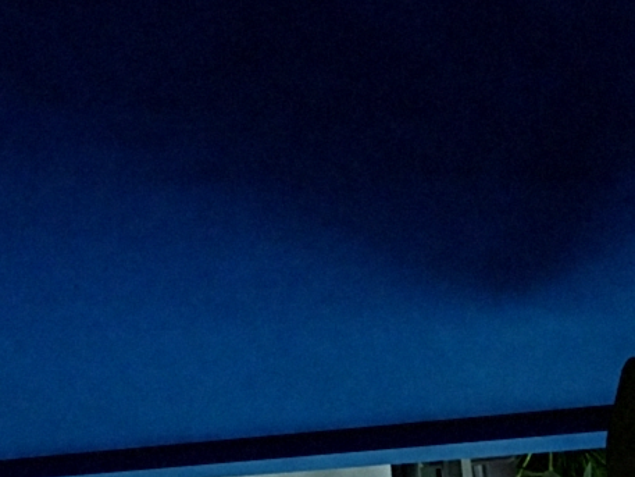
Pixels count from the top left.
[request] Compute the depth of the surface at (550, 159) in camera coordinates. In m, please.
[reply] 0.080 m
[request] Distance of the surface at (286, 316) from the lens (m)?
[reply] 0.107 m
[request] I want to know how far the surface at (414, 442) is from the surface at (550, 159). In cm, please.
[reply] 6.8 cm
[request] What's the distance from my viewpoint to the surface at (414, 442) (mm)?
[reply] 139 mm
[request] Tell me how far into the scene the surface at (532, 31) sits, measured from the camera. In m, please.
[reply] 0.066 m
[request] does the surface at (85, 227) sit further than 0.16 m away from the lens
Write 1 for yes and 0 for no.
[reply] 0
